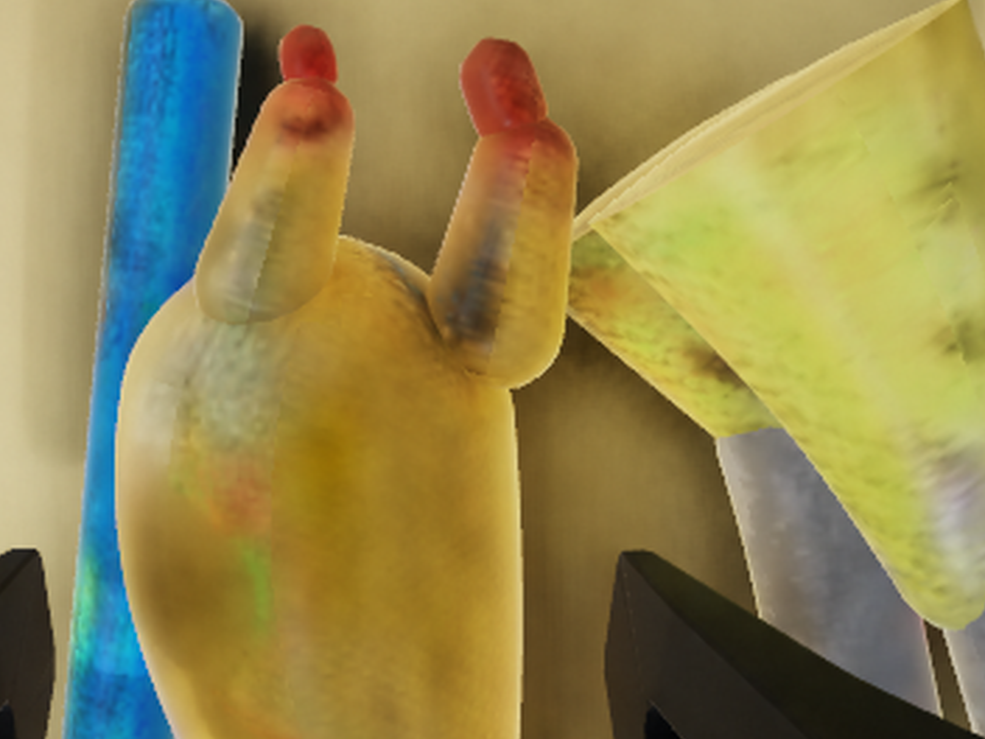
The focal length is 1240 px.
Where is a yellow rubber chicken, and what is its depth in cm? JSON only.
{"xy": [342, 720], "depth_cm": 11.6}
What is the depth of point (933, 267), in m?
0.091
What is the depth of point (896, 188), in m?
0.089
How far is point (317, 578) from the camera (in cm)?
11.2
